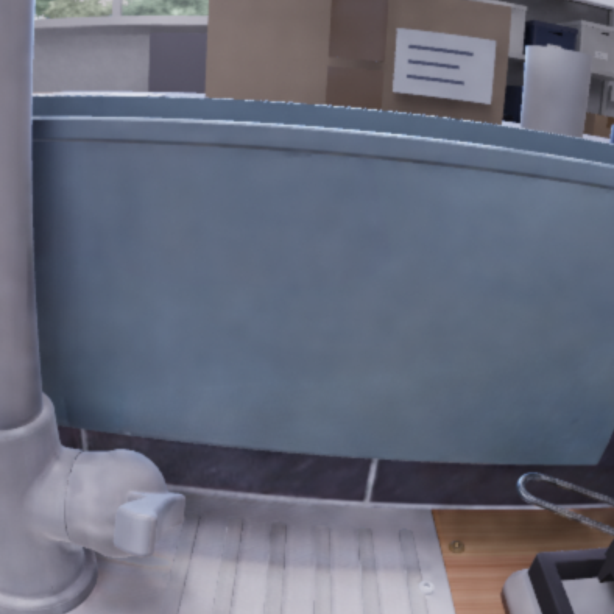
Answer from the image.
The tap lever at (103, 519) is at a depth of 165 mm.
Measured from the camera, point (546, 56) is 591 mm away.
The image puts point (454, 215) at a depth of 174 mm.
From the camera's viewpoint, the farther of point (119, 511) and point (292, 419) is point (292, 419).
The camera is separated from point (472, 3) by 454 mm.
Point (284, 273) appears at a camera distance of 183 mm.
